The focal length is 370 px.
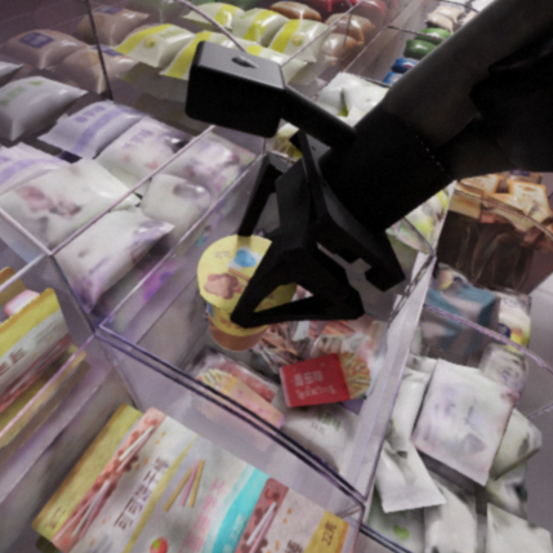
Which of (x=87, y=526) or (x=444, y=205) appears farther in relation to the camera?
(x=444, y=205)

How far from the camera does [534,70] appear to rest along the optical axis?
0.130m

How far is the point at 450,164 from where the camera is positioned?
185mm

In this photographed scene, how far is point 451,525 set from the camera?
0.442m

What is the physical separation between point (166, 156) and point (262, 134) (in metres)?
0.297

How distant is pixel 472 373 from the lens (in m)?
0.535

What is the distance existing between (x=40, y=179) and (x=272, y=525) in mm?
368

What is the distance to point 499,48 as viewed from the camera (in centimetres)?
13.6

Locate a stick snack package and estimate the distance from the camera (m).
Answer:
[291, 531], 0.296 m

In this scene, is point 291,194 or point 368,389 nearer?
point 291,194

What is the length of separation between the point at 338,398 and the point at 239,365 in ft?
0.431

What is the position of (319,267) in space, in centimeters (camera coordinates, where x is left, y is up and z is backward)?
(-2.0, 0.4, -17.9)

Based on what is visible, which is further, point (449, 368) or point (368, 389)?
point (449, 368)

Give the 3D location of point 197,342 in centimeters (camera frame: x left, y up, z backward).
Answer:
(11.6, -9.6, -53.3)

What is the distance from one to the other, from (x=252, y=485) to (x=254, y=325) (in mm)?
169

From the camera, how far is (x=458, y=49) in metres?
0.146

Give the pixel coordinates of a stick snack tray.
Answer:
[339, 375]

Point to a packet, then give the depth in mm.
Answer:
(462,440), 487 mm

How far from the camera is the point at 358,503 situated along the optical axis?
0.280 meters

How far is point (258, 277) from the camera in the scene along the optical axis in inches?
7.78

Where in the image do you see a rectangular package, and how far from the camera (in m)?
(196, 529), 0.291 m
